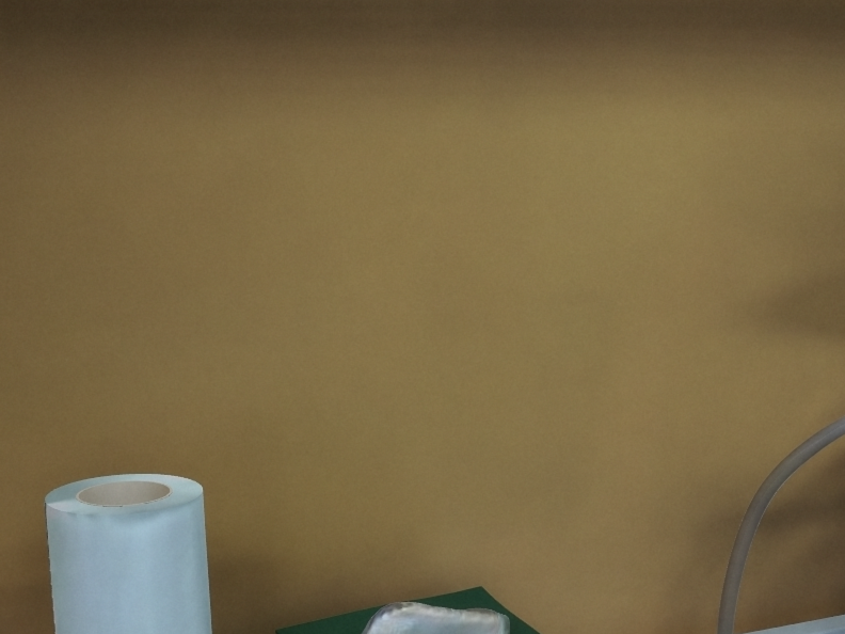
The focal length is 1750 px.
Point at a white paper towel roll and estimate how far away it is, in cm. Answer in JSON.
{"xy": [150, 544], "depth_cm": 71.9}
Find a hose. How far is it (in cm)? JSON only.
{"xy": [734, 570], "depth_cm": 95.1}
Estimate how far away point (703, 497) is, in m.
1.002
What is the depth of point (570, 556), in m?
0.969
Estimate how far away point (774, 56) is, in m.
0.953
